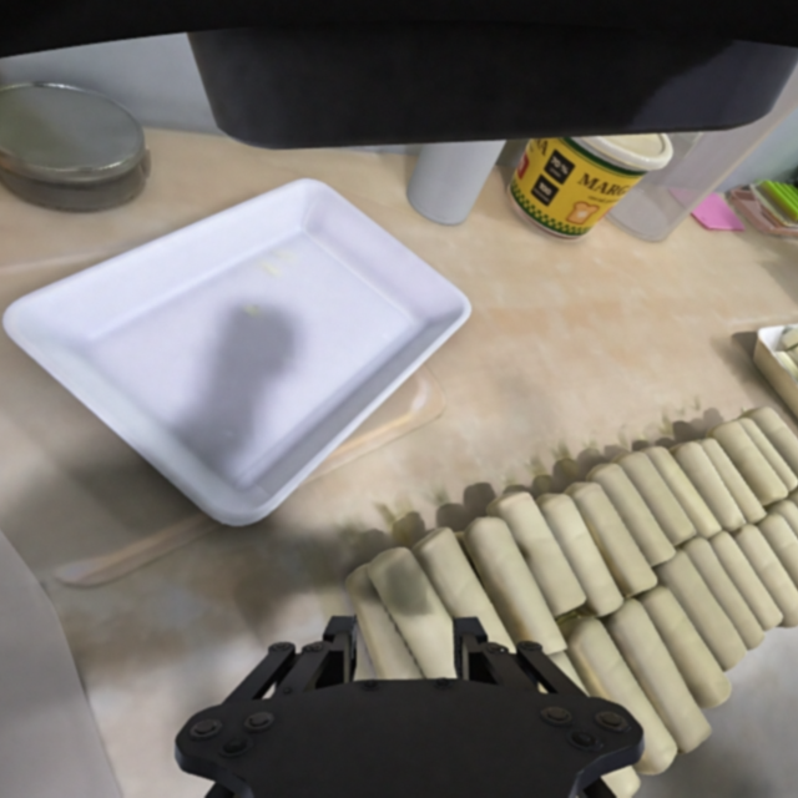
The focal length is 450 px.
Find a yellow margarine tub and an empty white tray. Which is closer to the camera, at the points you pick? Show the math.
Yellow margarine tub: pixel (545, 190), depth ≈ 46.1 cm
Empty white tray: pixel (278, 365), depth ≈ 29.8 cm
Compare the depths: 29.8 < 46.1
Closer: empty white tray
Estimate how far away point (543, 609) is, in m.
0.221
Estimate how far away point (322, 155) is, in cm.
44.1
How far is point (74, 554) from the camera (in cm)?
21.3
